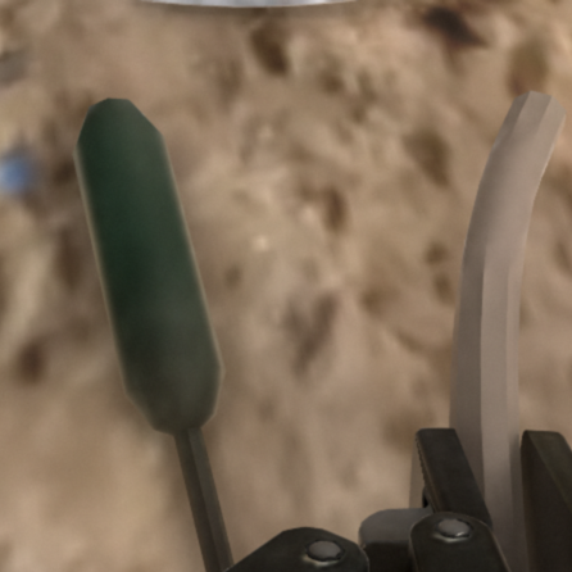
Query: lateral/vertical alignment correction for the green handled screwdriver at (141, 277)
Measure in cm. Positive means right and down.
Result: (-7.4, -2.3)
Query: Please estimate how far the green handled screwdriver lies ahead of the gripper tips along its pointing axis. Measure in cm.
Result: 6.3
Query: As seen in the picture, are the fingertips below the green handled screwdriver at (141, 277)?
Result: yes
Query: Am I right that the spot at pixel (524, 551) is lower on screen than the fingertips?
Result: yes
